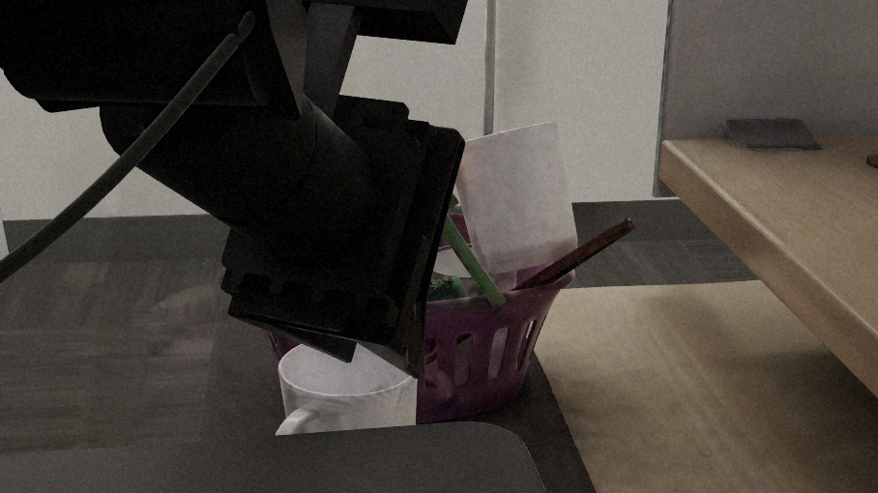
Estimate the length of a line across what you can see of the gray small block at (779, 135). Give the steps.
Real span ~ 6.2 cm
Endpoints: (728, 135), (813, 135)
Span in pixels = 813 - 728 = 85 px
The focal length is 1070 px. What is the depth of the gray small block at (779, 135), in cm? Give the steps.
Depth = focal length * real span / span in pixels = 1070 * 6.2 / 85 = 78.0 cm
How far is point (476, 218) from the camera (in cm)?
64.4
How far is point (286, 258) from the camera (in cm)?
43.4
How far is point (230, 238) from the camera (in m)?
0.46
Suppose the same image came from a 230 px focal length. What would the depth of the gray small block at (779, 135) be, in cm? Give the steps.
Depth = focal length * real span / span in pixels = 230 * 6.2 / 85 = 16.8 cm
